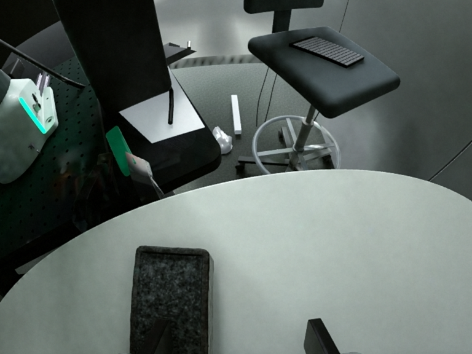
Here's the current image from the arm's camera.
the black rectangular slab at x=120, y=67 alignment move from the tool axis = Left 15.8 centimeters; up 22.4 centimeters.
the surface at x=217, y=294 left or right of hand = Left.
lateral correction for the surface at x=131, y=10 = Left.
the surface at x=345, y=317 L/R of the fingertips = Right.
